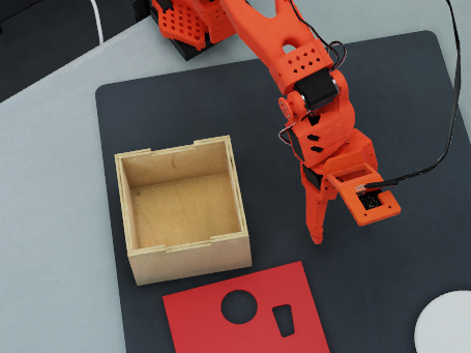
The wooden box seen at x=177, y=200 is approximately 12.3 cm in width.
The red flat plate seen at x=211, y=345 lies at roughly 113.3 cm from the camera.
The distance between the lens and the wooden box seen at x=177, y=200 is 121.1 cm.
